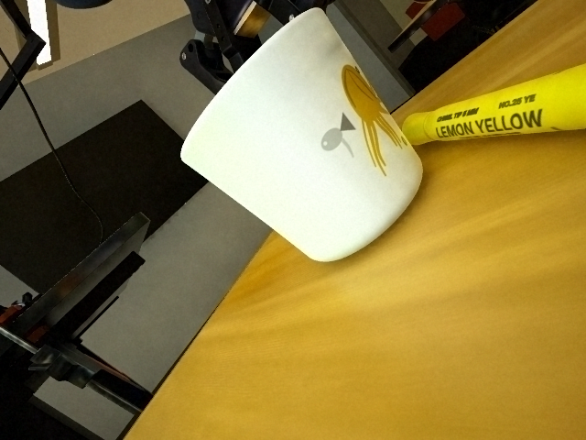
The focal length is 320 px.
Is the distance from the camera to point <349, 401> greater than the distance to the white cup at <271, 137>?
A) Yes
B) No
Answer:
B
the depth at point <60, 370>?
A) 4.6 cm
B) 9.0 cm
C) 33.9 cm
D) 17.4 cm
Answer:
C
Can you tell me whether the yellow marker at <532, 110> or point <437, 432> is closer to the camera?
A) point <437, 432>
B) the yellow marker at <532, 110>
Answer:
A
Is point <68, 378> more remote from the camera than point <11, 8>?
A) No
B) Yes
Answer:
A
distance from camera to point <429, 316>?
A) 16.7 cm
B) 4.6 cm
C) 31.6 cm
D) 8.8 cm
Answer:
D
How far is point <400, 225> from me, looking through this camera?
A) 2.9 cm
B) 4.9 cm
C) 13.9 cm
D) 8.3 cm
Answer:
C
